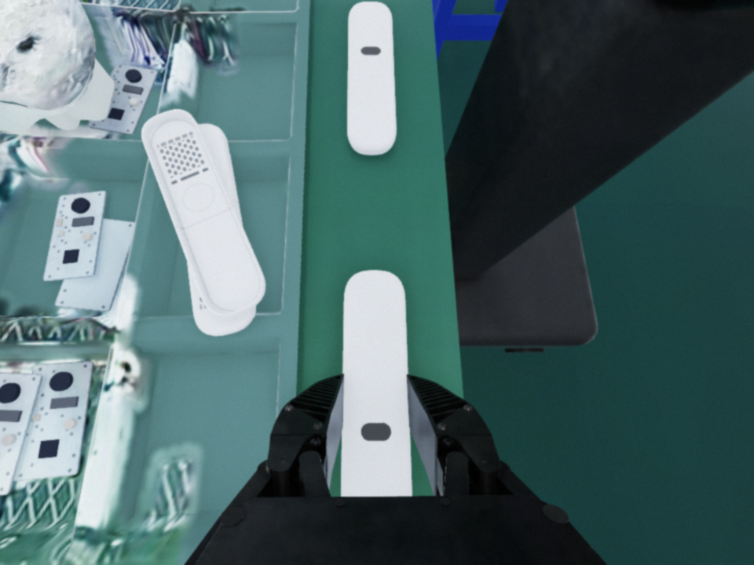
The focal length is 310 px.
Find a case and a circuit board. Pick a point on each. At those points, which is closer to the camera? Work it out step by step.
Case: pixel (221, 265), depth ≈ 18.7 cm
Circuit board: pixel (66, 245), depth ≈ 21.3 cm
Comparison: 18.7 < 21.3
Closer to the camera: case
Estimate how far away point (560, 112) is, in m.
0.24
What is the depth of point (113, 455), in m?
0.17
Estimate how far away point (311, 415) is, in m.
0.14
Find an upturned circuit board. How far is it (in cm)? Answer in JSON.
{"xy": [89, 296], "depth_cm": 20.6}
